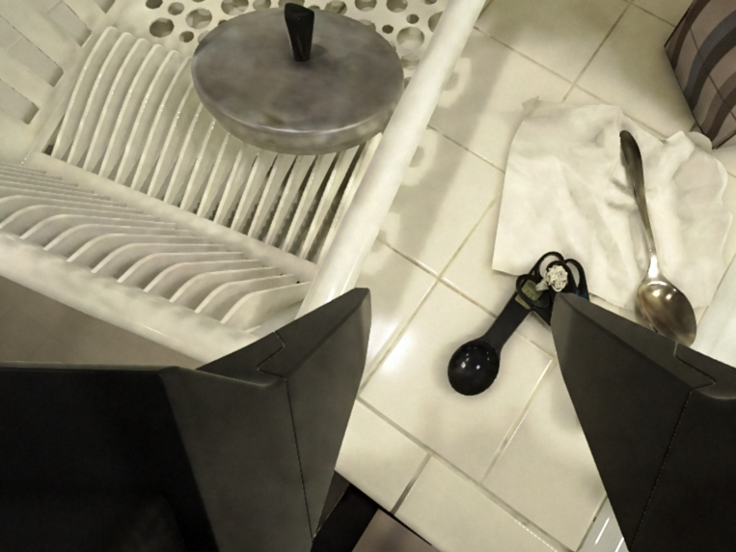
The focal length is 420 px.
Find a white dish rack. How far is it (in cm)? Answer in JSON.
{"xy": [167, 297], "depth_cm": 23.9}
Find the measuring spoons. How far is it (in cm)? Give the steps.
Pixel: (472, 372)
Opposite edges: (448, 379), (581, 264)
Apparent span = √((581 - 448)² + (379 - 264)²) = 176 px
Actual span ≈ 13.6 cm
Distance = focal length · actual span / apparent span = 420 · 13.6 / 176 = 32.5 cm
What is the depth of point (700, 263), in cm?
33.3
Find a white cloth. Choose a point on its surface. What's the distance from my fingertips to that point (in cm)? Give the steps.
Where the fingertips would meet: at (462, 309), depth ≈ 11.2 cm
White cloth: at (551, 192), depth ≈ 34.6 cm
Forward = object depth - fingertip depth = 34.6 - 11.2 = 23.4 cm
Right of the fingertips ≈ 9.3 cm
Down from the fingertips ≈ -8.8 cm
Straight-line distance = √(forward² + right² + down²) = √(23.4² + 9.3² + (-8.8)²) = 26.7 cm
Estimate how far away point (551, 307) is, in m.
0.322
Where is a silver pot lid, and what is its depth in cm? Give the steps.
Pixel: (270, 63)
Opposite edges: (280, 153), (312, 7)
Apparent span = √((312 - 280)² + (153 - 7)²) = 149 px
Actual span ≈ 10.0 cm
Distance = focal length · actual span / apparent span = 420 · 10.0 / 149 = 28.2 cm
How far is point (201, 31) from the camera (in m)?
0.369
